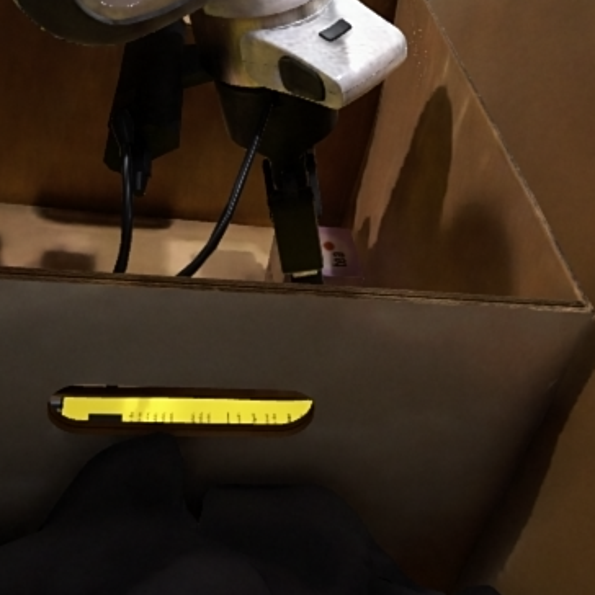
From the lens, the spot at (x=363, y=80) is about 45.6 cm away.
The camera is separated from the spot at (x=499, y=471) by 39.0 cm.
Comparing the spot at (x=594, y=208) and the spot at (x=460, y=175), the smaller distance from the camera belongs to the spot at (x=594, y=208).
